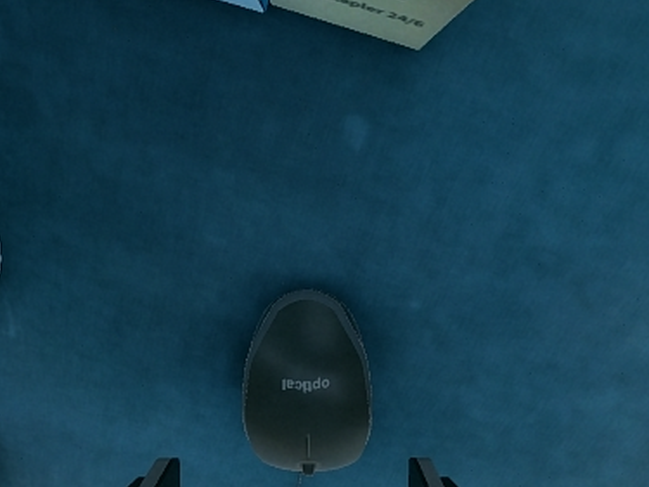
How far away does the surface at [322, 406] sit from the point where this was shot? Answer in a sentence.
That's 12.6 centimetres.
Less than 20 centimetres from the camera: is that where the black mouse at [284, 364] is?
yes
I want to know how far the surface at [263, 347] is from the camera. Tell me briefly.
13.0 centimetres, roughly.
